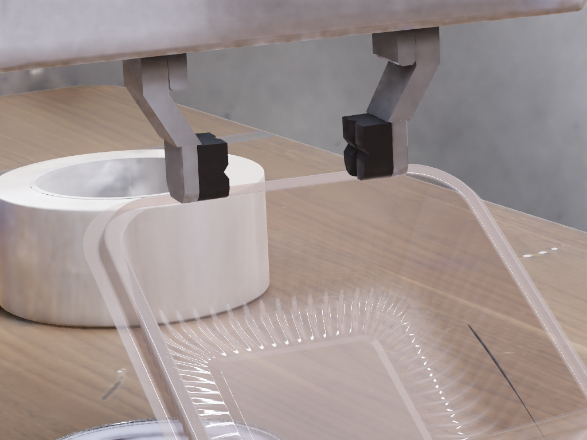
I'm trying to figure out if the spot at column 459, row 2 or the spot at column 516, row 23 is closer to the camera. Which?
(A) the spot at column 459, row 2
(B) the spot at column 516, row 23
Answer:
(A)
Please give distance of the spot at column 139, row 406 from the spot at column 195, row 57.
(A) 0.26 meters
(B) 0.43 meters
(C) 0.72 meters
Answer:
(C)
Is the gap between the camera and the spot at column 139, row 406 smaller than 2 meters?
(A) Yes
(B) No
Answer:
(A)
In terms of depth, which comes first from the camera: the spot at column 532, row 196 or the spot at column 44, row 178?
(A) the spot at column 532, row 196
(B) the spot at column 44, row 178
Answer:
(B)
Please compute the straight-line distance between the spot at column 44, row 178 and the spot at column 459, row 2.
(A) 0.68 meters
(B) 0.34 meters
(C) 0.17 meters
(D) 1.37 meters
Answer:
(B)
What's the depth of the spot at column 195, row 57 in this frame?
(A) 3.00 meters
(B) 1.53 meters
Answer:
(B)
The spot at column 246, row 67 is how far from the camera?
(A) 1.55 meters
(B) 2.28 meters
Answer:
(A)
